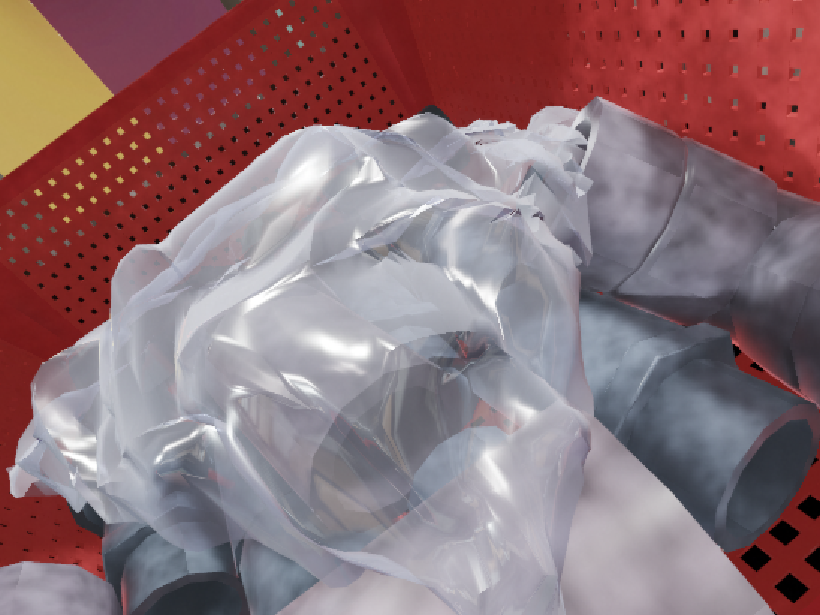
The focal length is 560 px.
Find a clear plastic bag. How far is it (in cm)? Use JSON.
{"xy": [274, 412], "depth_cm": 4.0}
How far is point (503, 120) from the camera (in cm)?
23.9
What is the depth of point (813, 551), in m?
0.109
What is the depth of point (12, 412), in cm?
22.0
